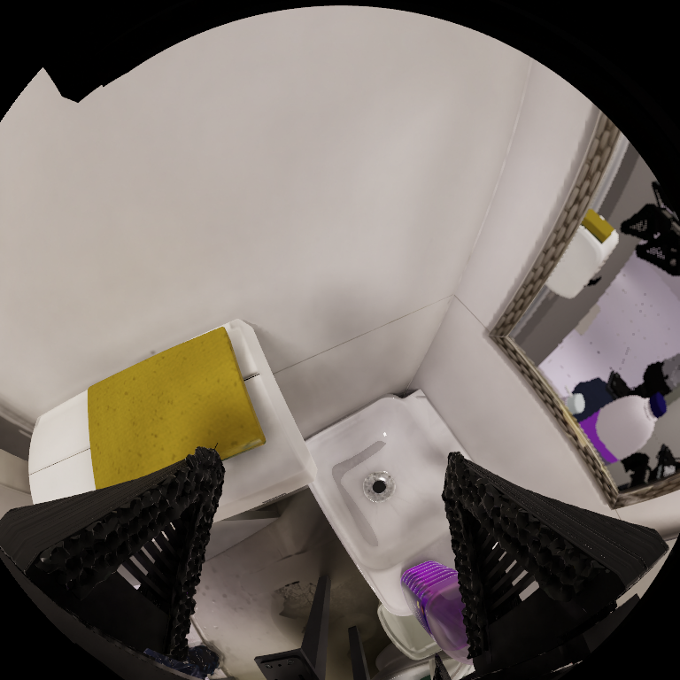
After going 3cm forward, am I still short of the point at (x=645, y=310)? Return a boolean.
True
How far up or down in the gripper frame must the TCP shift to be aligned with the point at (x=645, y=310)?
Move the gripper 5.6cm up.
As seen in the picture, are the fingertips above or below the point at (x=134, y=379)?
The fingertips appear below the point at (x=134, y=379) in the picture.
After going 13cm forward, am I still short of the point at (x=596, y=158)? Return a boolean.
False
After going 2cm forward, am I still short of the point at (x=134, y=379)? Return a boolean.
True
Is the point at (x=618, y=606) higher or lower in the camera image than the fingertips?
The point at (x=618, y=606) is lower in the camera image.
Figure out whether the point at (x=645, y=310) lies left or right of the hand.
I'm going with right.
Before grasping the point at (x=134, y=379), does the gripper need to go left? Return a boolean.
True
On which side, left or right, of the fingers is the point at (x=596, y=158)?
Easy: right.
